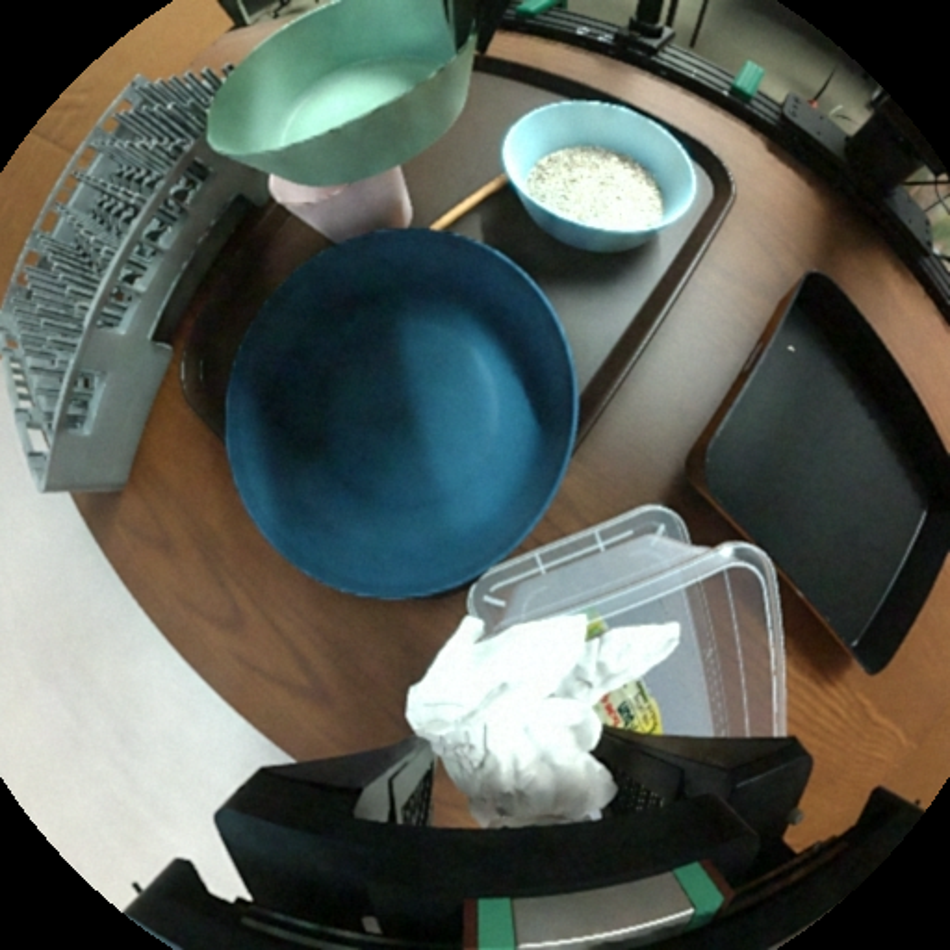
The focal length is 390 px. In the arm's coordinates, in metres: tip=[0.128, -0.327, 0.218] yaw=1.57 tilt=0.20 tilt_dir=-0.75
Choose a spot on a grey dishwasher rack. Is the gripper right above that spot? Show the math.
Grey dishwasher rack: at (97, 351)
Going straight down, the gripper lands at: (520, 608)
Error right in the picture ≈ -0.322 m
Error up in the picture ≈ 0.182 m
Picture right, in the arm's axes = (cos(yaw), sin(yaw)) = (cos(1.57), sin(1.57)) = (0.001, 1.000)
Picture up, in the arm's axes = (-sin(yaw), cos(yaw)) = (-1.000, 0.001)
Move = error right * picture right + error up * picture up = -0.322 * (0.001, 1.000) + 0.182 * (-1.000, 0.001) = (-0.182, -0.322) m
Goal = tip + move = (0.128, -0.327) + (-0.182, -0.322) = (-0.054, -0.649) m
Length of the move = sqrt((-0.182)^2 + (-0.322)^2) = 0.370 m
Lined up (within 0.02 m)? 0.370 >= 0.02, so no
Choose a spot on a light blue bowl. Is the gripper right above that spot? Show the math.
Light blue bowl: at (633, 141)
Going straight down, the gripper lands at: (520, 608)
Error right in the picture ≈ 0.086 m
Error up in the picture ≈ 0.317 m
Picture right, in the arm's axes = (cos(yaw), sin(yaw)) = (cos(1.57), sin(1.57)) = (0.001, 1.000)
Picture up, in the arm's axes = (-sin(yaw), cos(yaw)) = (-1.000, 0.001)
Move = error right * picture right + error up * picture up = 0.086 * (0.001, 1.000) + 0.317 * (-1.000, 0.001) = (-0.317, 0.086) m
Goal = tip + move = (0.128, -0.327) + (-0.317, 0.086) = (-0.189, -0.241) m
Length of the move = sqrt((-0.317)^2 + 0.086^2) = 0.328 m
Lined up (within 0.02 m)? 0.328 >= 0.02, so no
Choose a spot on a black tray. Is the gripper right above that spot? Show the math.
Black tray: at (865, 470)
Going straight down, the gripper lands at: (520, 608)
Error right in the picture ≈ 0.277 m
Error up in the picture ≈ 0.088 m
Picture right, in the arm's axes = (cos(yaw), sin(yaw)) = (cos(1.57), sin(1.57)) = (0.001, 1.000)
Picture up, in the arm's axes = (-sin(yaw), cos(yaw)) = (-1.000, 0.001)
Move = error right * picture right + error up * picture up = 0.277 * (0.001, 1.000) + 0.088 * (-1.000, 0.001) = (-0.088, 0.277) m
Goal = tip + move = (0.128, -0.327) + (-0.088, 0.277) = (0.040, -0.050) m
Length of the move = sqrt((-0.088)^2 + 0.277^2) = 0.291 m
Lined up (within 0.02 m)? 0.291 >= 0.02, so no
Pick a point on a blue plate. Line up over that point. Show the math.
Blue plate: at (420, 396)
Going straight down, the gripper lands at: (520, 608)
Error right in the picture ≈ -0.062 m
Error up in the picture ≈ 0.131 m
Picture right, in the arm's axes = (cos(yaw), sin(yaw)) = (cos(1.57), sin(1.57)) = (0.001, 1.000)
Picture up, in the arm's axes = (-sin(yaw), cos(yaw)) = (-1.000, 0.001)
Move = error right * picture right + error up * picture up = -0.062 * (0.001, 1.000) + 0.131 * (-1.000, 0.001) = (-0.131, -0.062) m
Goal = tip + move = (0.128, -0.327) + (-0.131, -0.062) = (-0.003, -0.389) m
Length of the move = sqrt((-0.131)^2 + (-0.062)^2) = 0.145 m
Lined up before moving (within 0.02 m)? 0.145 >= 0.02, so no
